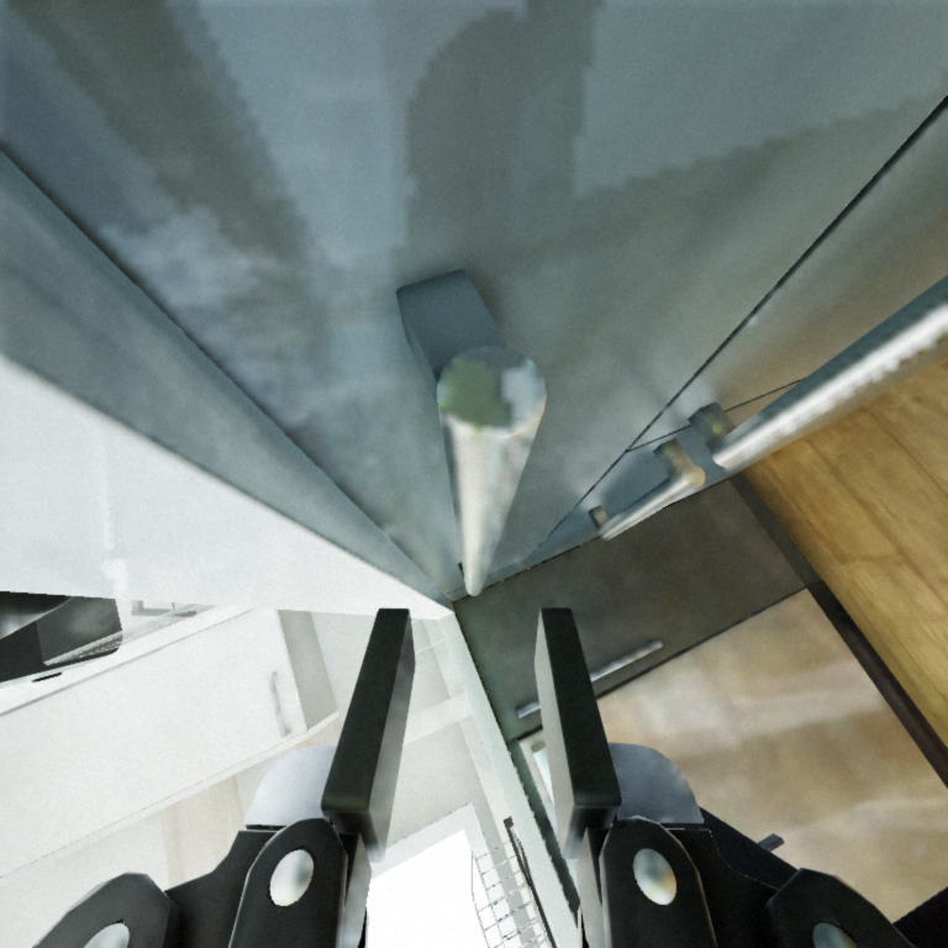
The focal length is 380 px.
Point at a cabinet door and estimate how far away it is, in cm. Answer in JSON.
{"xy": [209, 710], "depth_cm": 109.8}
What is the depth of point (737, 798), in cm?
73.6
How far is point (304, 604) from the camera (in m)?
0.152
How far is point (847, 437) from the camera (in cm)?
78.3
